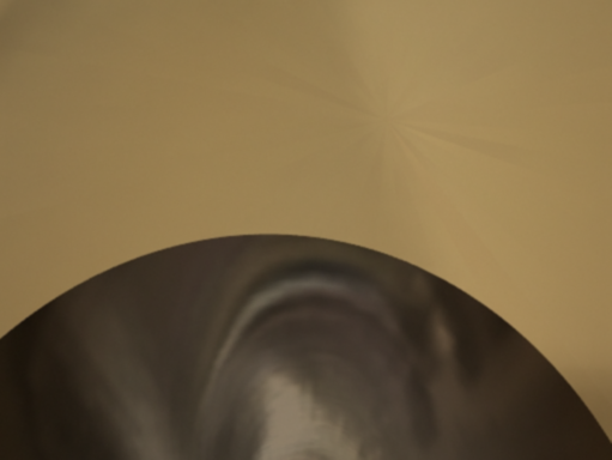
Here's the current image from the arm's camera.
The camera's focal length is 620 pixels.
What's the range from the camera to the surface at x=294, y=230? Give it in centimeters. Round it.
~2 cm.

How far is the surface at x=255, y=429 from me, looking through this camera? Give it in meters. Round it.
~0.12 m.

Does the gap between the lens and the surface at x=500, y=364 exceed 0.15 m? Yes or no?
No.

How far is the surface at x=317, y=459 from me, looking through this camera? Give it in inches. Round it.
~6 in.

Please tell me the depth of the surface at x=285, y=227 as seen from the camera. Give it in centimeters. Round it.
~2 cm.

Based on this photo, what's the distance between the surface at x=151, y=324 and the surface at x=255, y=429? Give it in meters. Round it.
~0.06 m.

